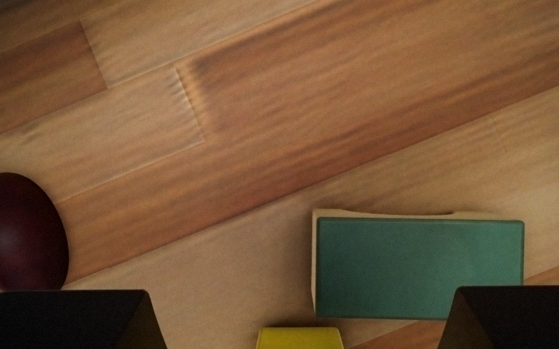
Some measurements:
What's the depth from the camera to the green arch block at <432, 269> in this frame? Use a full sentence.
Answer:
Seen from the camera, the green arch block at <432, 269> lies at a depth of 12.9 cm.
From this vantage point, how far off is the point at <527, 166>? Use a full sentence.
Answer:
From the viewpoint of this photo, the point at <527, 166> is 15.8 cm away.
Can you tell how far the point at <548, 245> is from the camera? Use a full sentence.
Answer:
The z-distance from the camera to the point at <548, 245> is 15.8 cm.
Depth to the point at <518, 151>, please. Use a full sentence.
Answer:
Measured from the camera, the point at <518, 151> is 15.8 cm away.
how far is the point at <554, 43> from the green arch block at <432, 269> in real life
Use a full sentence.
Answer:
The point at <554, 43> lies at a distance from the green arch block at <432, 269> of about 9.6 cm.
